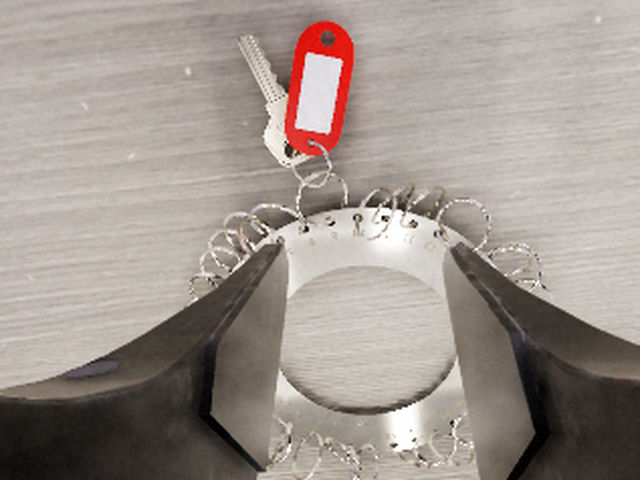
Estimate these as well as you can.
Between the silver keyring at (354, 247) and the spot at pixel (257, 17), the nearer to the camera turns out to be the spot at pixel (257, 17).
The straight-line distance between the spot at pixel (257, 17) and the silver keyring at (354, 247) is 97 millimeters.
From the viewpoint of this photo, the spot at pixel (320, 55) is 187 millimeters away.
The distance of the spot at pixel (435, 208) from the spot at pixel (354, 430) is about 127 millimeters.
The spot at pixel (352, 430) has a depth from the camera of 267 millimeters.
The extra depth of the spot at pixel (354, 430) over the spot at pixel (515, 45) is 83 millimeters.
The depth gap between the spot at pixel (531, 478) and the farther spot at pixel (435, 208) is 126 millimeters.
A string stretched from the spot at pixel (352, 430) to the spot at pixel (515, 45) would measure 196 millimeters.
